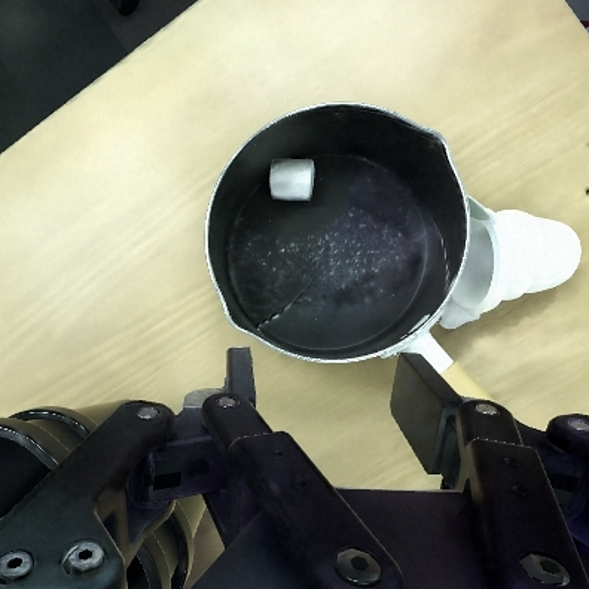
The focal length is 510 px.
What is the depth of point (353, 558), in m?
0.069
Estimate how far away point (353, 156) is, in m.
0.388
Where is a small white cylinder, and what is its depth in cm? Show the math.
Pixel: (299, 188)
Endpoints: (269, 179), (313, 179)
Apparent size = 313 - 269 = 44 px
Actual size ≈ 3.2 cm
Depth = focal length · actual size / apparent size = 510 · 3.2 / 44 = 37.1 cm
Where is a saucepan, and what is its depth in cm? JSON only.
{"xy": [266, 265], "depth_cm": 40.2}
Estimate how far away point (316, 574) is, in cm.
6.9
